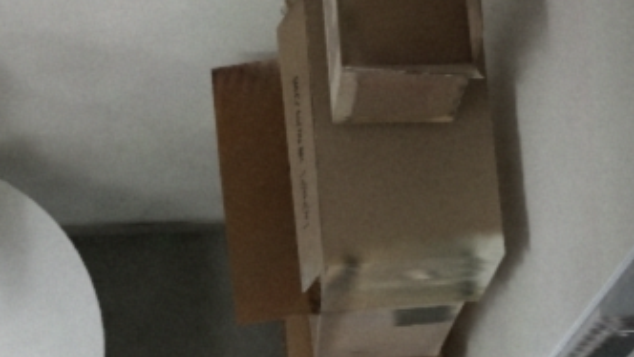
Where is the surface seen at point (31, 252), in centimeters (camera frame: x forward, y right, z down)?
(381.5, -63.9, 16.7)

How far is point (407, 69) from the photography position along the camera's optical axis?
2.678 meters

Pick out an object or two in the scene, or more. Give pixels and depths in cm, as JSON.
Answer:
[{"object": "carton", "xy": [392, 48], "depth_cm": 272.7}]

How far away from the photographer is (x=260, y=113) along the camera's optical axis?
334.3 centimetres

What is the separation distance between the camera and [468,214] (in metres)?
2.944

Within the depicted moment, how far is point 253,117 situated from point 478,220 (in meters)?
0.596

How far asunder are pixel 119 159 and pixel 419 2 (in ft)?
4.747

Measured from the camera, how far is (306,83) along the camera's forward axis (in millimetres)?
3027

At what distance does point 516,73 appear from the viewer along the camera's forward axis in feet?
9.926

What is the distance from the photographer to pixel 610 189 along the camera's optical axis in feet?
7.658

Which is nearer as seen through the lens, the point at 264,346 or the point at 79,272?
the point at 79,272

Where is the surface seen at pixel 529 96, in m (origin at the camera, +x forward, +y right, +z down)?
(2.905, 0.358, -0.139)

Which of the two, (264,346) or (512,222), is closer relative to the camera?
(512,222)

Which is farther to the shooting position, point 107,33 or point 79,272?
point 79,272

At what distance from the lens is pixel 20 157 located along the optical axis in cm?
398.1

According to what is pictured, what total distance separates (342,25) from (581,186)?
1.571ft

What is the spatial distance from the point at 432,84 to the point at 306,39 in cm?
32.1

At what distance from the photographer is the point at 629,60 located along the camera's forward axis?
219.2cm
